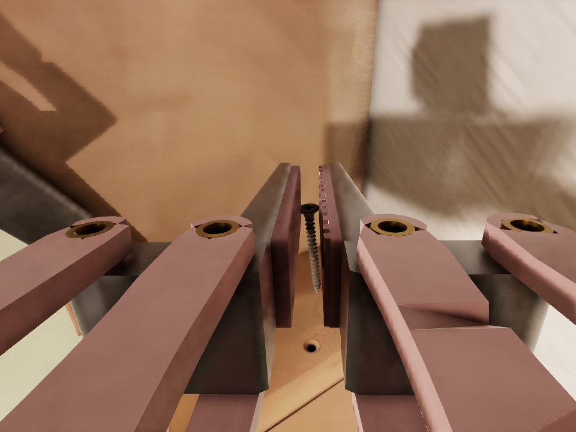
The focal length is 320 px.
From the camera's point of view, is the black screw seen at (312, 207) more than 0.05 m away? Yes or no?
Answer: Yes
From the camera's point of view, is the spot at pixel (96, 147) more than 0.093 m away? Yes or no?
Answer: Yes
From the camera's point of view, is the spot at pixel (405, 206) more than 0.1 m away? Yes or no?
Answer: Yes
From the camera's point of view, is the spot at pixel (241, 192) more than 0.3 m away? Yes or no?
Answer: No
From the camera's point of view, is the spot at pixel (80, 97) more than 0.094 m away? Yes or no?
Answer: Yes
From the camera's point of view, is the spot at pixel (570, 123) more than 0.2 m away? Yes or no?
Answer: No
